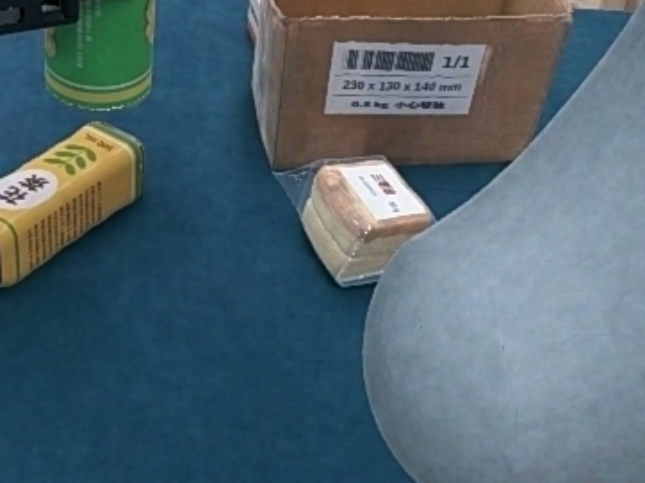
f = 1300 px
The wrapped sandwich pack located at (371, 193) sits 99.2 cm from the camera.
The photo places the brown cardboard box located at (435, 22) at a depth of 103.9 cm.
In terms of distance to the camera, between the spot at (510, 148) and the spot at (236, 284) the larger belongs to the spot at (510, 148).
